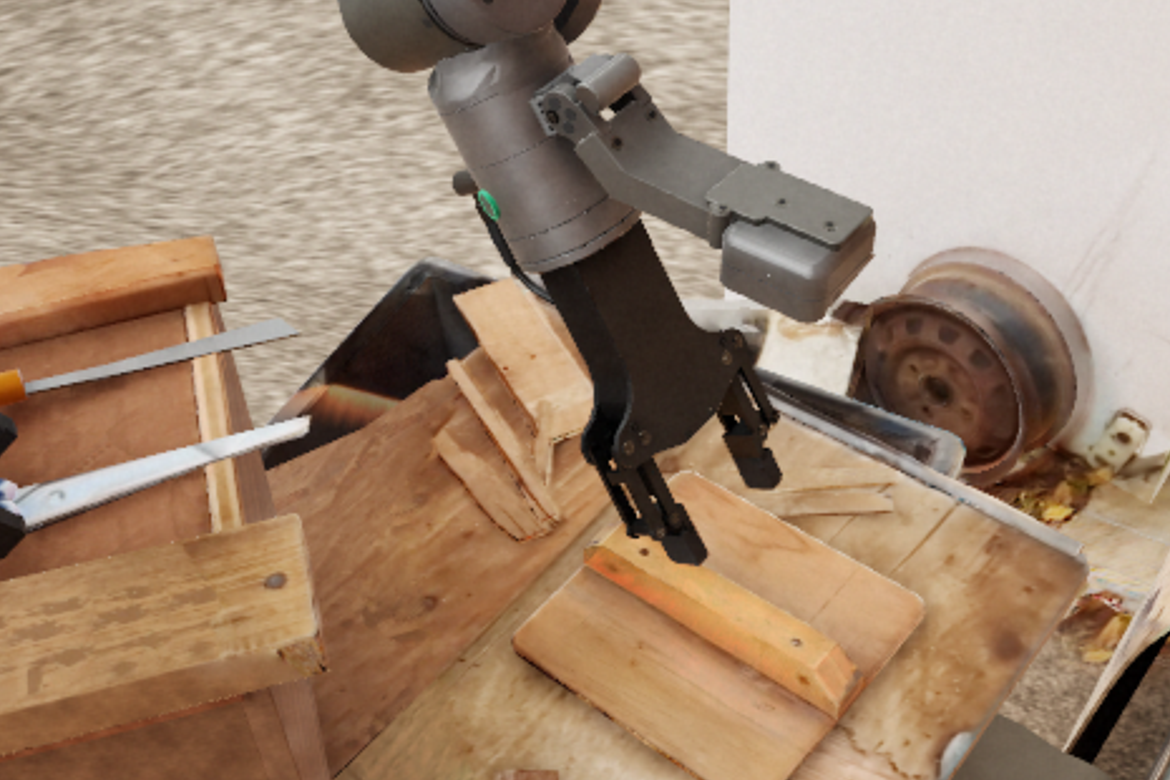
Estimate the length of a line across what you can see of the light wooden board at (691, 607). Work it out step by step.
Actual span ~ 14.8 cm
Edges: (591, 538), (844, 713)
Apparent span = sqrt((844 - 591)**2 + (713 - 538)**2) = 308 px
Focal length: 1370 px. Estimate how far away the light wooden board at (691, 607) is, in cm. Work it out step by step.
Depth = focal length * actual span / apparent span = 1370 * 14.8 / 308 = 65.8 cm
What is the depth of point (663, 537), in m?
0.59
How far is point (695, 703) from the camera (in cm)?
65.2
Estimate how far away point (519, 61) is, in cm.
51.3
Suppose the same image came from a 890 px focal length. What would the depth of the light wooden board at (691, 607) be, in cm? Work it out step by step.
Depth = focal length * actual span / apparent span = 890 * 14.8 / 308 = 42.8 cm
